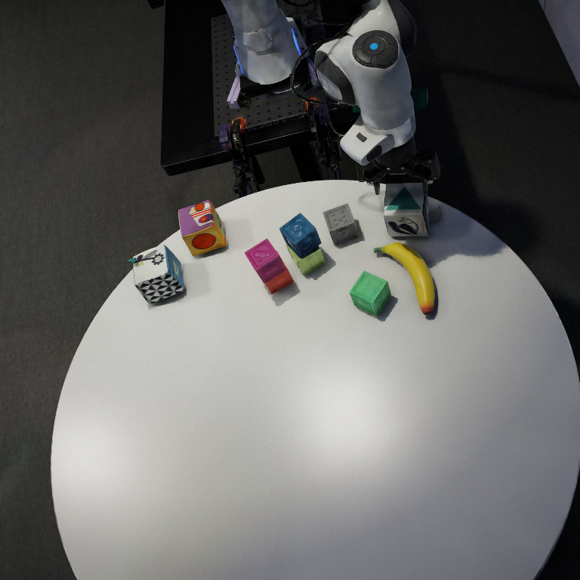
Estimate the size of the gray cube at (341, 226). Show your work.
Actual size ≈ 7.4 cm
Edges: (335, 207), (346, 241)
Apparent size = √((346 − 335)² + (241 − 207)²) = 36 px
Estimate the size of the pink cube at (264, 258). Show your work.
Actual size ≈ 7.3 cm
Edges: (256, 245), (275, 276)
Apparent size = √((275 − 256)² + (276 − 245)²) = 36 px
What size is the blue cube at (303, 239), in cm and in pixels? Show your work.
Actual size ≈ 7.3 cm
Edges: (289, 220), (311, 250)
Apparent size = √((311 − 289)² + (250 − 220)²) = 37 px
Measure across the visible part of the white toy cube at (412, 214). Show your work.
Actual size ≈ 10.6 cm
Edges: (412, 182), (412, 236)
Apparent size = 236 − 182 = 54 px
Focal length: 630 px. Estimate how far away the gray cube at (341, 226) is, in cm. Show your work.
Depth = focal length × actual size ÷ apparent size = 630 × 7.4 ÷ 36 = 129.5 cm
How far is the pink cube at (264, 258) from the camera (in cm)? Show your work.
Depth = focal length × actual size ÷ apparent size = 630 × 7.3 ÷ 36 = 127.8 cm
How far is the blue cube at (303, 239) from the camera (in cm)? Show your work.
Depth = focal length × actual size ÷ apparent size = 630 × 7.3 ÷ 37 = 124.3 cm
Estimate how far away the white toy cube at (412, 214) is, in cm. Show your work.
Depth = focal length × actual size ÷ apparent size = 630 × 10.6 ÷ 54 = 123.7 cm
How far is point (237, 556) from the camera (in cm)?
106.1
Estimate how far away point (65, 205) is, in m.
2.702
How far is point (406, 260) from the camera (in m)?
1.219
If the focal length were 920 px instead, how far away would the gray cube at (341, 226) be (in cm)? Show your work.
Depth = focal length × actual size ÷ apparent size = 920 × 7.4 ÷ 36 = 189.1 cm
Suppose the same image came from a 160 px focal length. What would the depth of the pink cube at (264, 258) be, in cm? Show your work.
Depth = focal length × actual size ÷ apparent size = 160 × 7.3 ÷ 36 = 32.4 cm
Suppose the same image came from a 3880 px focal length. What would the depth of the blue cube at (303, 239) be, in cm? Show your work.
Depth = focal length × actual size ÷ apparent size = 3880 × 7.3 ÷ 37 = 765.5 cm
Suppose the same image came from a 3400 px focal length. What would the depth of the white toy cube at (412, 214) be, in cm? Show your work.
Depth = focal length × actual size ÷ apparent size = 3400 × 10.6 ÷ 54 = 667.4 cm
